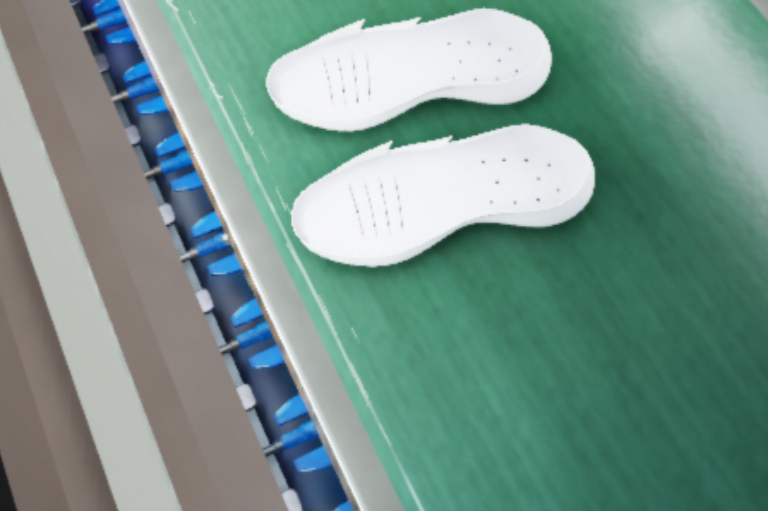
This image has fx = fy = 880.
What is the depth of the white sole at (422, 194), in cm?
71.6
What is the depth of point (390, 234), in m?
0.714
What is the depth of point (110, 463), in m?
0.340
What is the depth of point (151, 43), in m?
0.811
